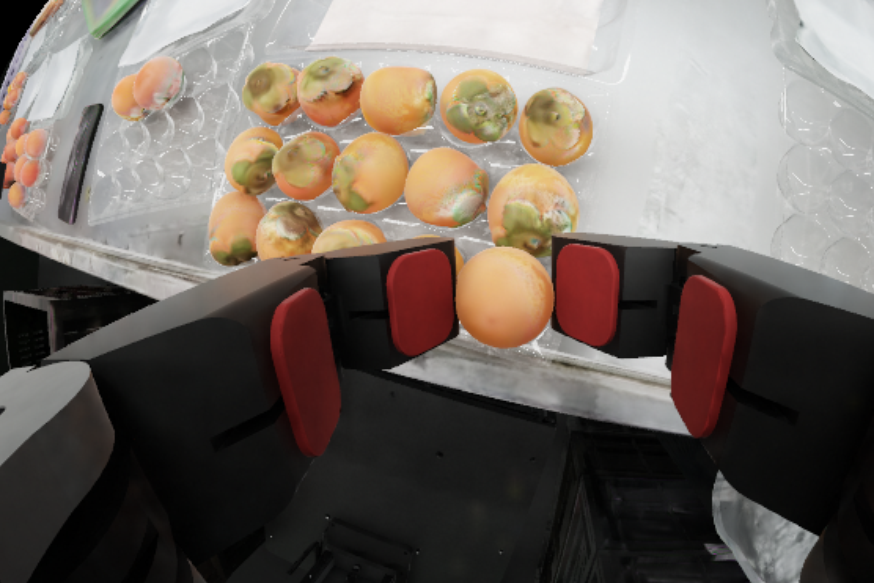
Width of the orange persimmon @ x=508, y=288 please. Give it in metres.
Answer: 0.037
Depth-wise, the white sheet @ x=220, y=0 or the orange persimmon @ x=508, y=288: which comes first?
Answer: orange persimmon
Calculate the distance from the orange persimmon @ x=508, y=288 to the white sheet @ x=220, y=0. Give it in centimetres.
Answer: 39.3
